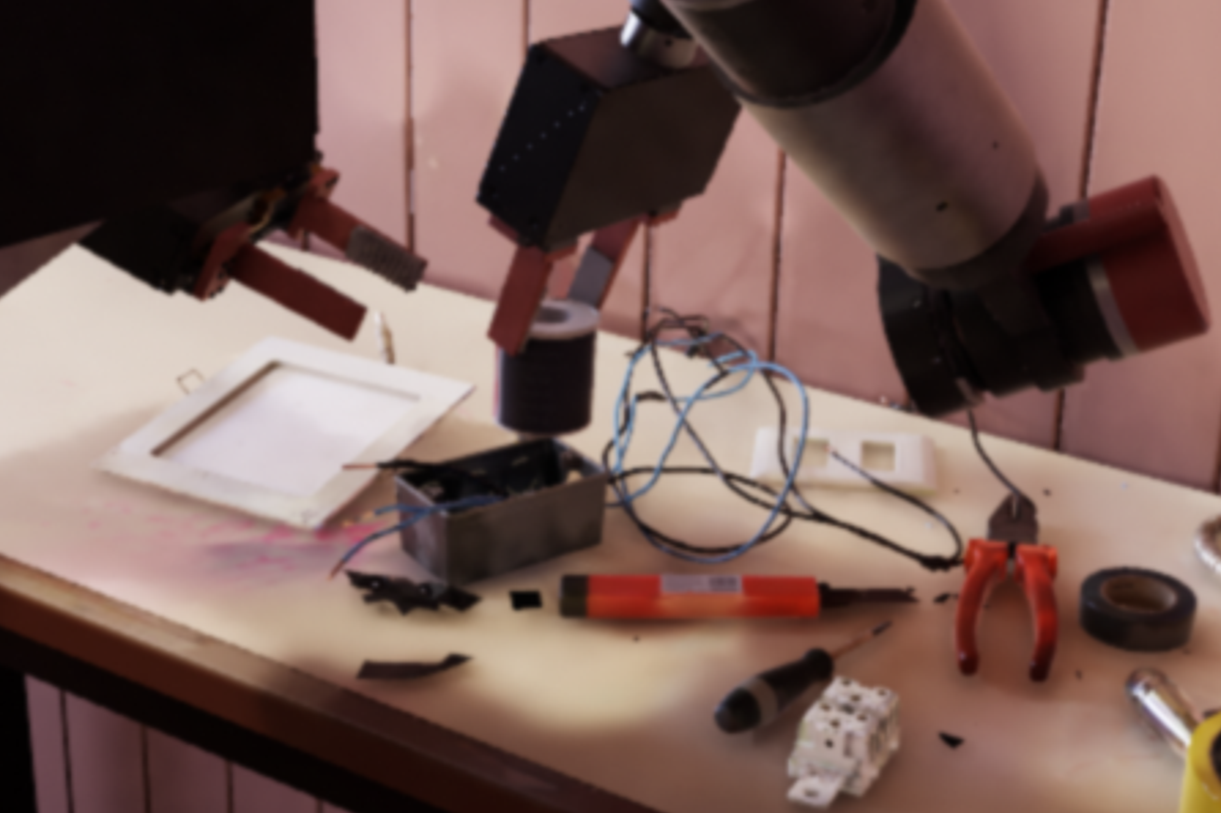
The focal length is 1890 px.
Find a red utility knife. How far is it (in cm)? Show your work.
Location: (617, 606)
Opposite edges: (558, 596), (911, 596)
Span in the image = 911 - 558 = 353 px
Real span ≈ 19.7 cm
Depth = focal length * real span / span in the image = 1890 * 19.7 / 353 = 105.5 cm
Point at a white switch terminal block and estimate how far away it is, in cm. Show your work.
Location: (819, 759)
Opposite edges: (797, 732), (886, 759)
Span in the image = sqrt((886 - 797)^2 + (759 - 732)^2) = 93 px
Real span ≈ 4.6 cm
Depth = focal length * real span / span in the image = 1890 * 4.6 / 93 = 93.5 cm
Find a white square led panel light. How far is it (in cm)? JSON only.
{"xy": [302, 406], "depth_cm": 122.2}
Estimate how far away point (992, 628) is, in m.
1.051
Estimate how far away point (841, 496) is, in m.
1.197
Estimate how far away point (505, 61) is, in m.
1.424
